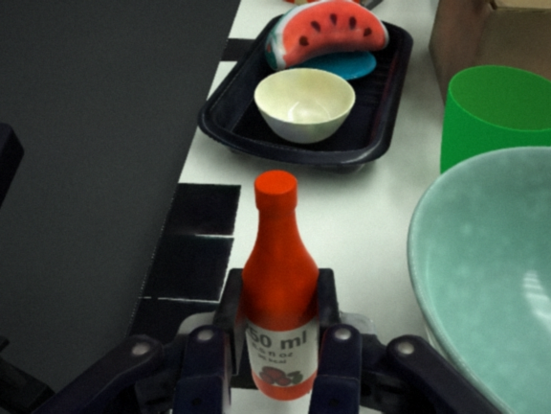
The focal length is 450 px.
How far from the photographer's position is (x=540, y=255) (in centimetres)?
25.5

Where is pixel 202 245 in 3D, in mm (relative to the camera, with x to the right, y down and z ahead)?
(-49, 26, 306)

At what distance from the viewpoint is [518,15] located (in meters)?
0.307

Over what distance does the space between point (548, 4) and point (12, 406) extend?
0.445 m

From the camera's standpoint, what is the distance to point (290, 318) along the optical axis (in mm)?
164

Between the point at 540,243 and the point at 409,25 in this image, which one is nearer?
the point at 540,243

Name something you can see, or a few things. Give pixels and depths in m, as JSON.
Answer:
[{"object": "red bottle", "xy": [290, 372], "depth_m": 0.185}, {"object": "small cream bowl", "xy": [325, 105], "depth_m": 0.395}, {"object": "watermelon slice", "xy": [318, 34], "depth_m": 0.417}]

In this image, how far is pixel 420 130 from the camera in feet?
1.274

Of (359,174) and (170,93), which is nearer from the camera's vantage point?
(359,174)

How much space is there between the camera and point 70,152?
1.606 metres

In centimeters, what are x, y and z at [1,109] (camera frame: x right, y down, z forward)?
(-105.1, -37.4, 179.8)

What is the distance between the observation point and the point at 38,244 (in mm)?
1321

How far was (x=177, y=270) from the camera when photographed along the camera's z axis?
0.958ft

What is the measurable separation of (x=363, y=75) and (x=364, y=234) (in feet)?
0.602

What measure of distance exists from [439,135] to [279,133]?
0.141 metres

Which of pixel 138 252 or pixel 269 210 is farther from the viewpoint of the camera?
pixel 138 252

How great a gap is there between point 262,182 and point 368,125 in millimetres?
269

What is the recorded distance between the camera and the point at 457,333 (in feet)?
0.773
